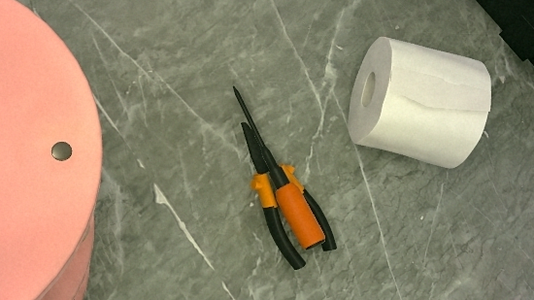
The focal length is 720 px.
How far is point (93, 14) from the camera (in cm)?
73.8
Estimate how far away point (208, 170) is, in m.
0.707
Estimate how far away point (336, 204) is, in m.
0.721
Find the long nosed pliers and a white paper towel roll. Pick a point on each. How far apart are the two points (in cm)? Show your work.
Long nosed pliers: pixel (267, 205), depth ≈ 69.3 cm
White paper towel roll: pixel (431, 94), depth ≈ 65.9 cm
Gap across the image ≈ 18.3 cm
Depth gap = 69.3 - 65.9 = 3.4 cm
Straight-line distance = sqrt(gap across the image^2 + depth gap^2) = sqrt(18.3^2 + 3.4^2) = 18.6 cm
